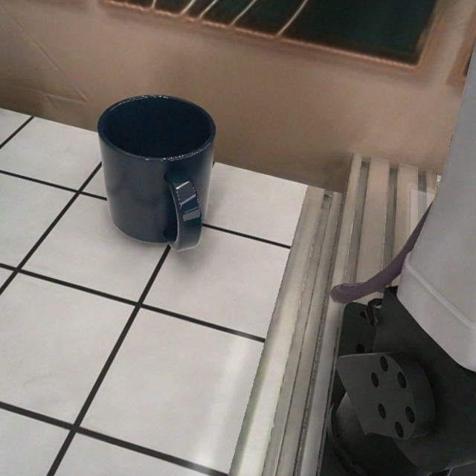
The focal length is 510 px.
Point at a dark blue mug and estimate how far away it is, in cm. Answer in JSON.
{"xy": [144, 191], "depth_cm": 37.5}
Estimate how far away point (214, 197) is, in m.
0.475
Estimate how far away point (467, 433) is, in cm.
18.7
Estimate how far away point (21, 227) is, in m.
0.424
